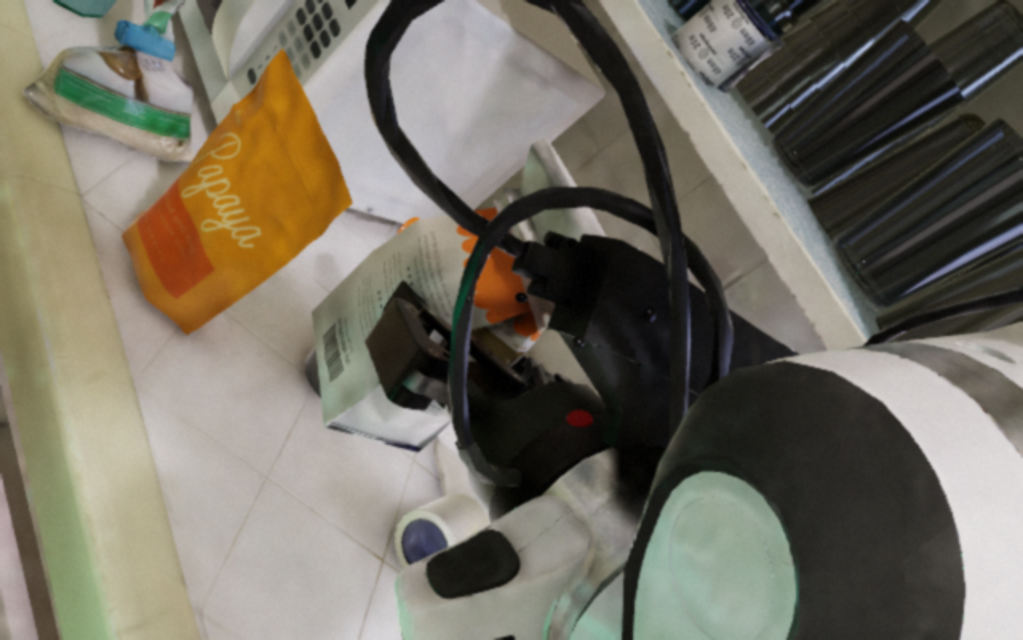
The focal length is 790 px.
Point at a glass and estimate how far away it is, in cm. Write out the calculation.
Location: (988, 207)
Opposite edges: (914, 180), (977, 263)
Size in the image = √((977 − 914)² + (263 − 180)²) = 104 px
True size ≈ 7.1 cm
Distance = focal length × true size ÷ size in the image = 790 × 7.1 ÷ 104 = 53.9 cm
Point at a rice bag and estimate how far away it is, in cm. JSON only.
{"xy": [85, 93], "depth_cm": 58.0}
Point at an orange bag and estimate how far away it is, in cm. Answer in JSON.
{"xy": [251, 210], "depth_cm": 53.0}
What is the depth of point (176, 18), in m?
0.791
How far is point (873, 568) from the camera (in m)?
0.154
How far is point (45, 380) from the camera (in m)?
0.474
